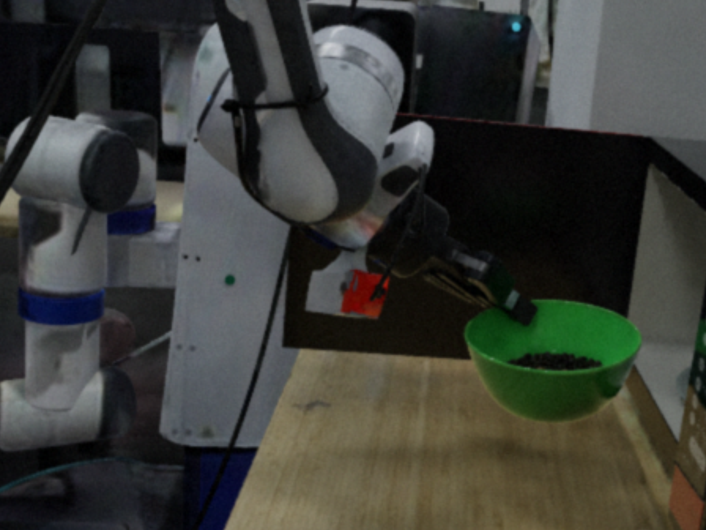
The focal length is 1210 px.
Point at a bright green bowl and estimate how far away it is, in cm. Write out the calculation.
Position in the image: (505, 354)
Edge pixels: (472, 361), (635, 361)
Apparent size = 635 - 472 = 163 px
Physical size ≈ 14.0 cm
Distance = focal length × physical size / apparent size = 1210 × 14.0 / 163 = 103.9 cm
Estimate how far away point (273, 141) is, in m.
0.886
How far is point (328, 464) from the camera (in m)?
1.126
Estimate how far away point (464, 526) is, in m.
1.027
